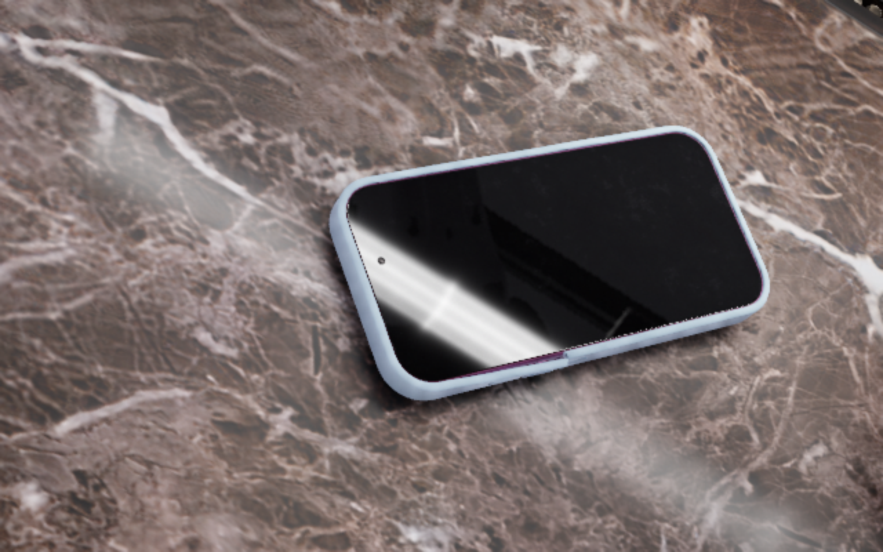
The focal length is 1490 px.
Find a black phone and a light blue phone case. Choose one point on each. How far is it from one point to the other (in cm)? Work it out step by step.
Black phone: at (504, 261), depth ≈ 49.4 cm
Light blue phone case: at (355, 275), depth ≈ 47.4 cm
Difference in the image plane ≈ 4.8 cm
Depth difference = 49.4 − 47.4 = 2.0 cm
Total distance = √(difference in the image plane² + depth difference²) = √(4.8² + 2.0²) = 5.2 cm
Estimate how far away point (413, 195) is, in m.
0.49
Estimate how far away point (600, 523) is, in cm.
47.9
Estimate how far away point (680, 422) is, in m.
0.51
